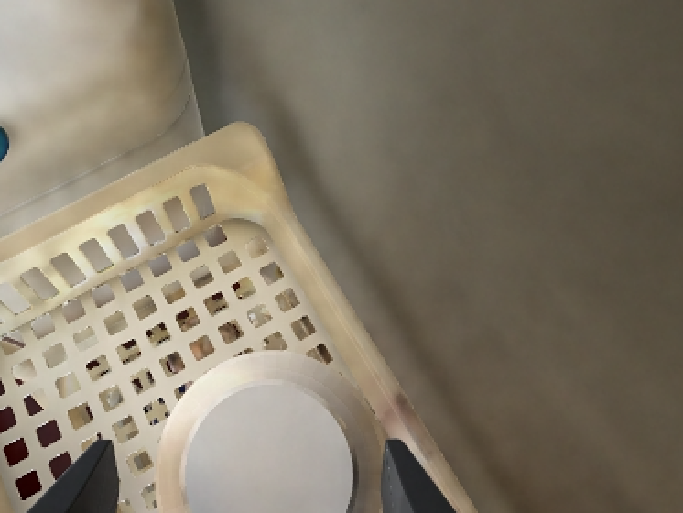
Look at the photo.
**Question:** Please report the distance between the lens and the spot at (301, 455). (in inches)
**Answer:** Estimated at 4.7 in.

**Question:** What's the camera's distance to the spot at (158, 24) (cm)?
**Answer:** 27.6 cm from the camera.

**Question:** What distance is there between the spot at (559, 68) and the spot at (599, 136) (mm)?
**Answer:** My estimate is 13 mm.

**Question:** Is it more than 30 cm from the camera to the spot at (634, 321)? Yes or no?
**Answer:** No

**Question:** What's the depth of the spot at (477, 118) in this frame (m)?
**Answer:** Roughly 0.136 m.

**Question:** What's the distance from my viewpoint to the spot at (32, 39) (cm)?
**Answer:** 23.1 cm from the camera.

